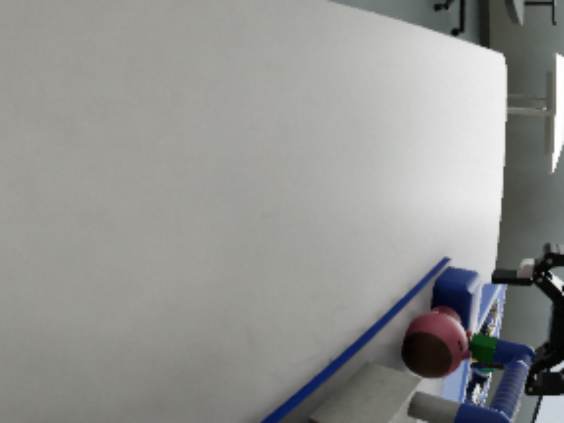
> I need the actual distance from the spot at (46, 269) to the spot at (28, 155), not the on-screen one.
about 34 millimeters
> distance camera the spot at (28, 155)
about 110 millimeters
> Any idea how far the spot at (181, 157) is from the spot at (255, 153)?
about 40 millimeters
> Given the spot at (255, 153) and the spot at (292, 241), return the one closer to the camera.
the spot at (255, 153)
